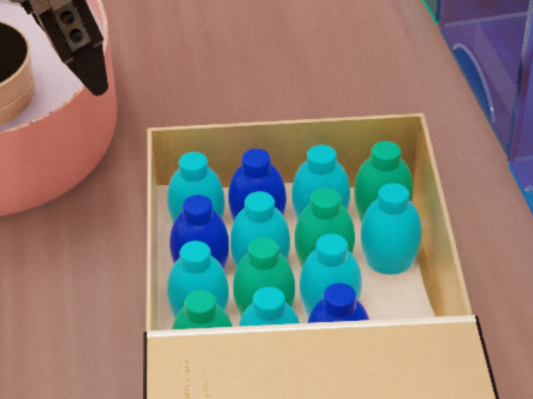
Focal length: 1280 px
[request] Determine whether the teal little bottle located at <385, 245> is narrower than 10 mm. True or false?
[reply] False
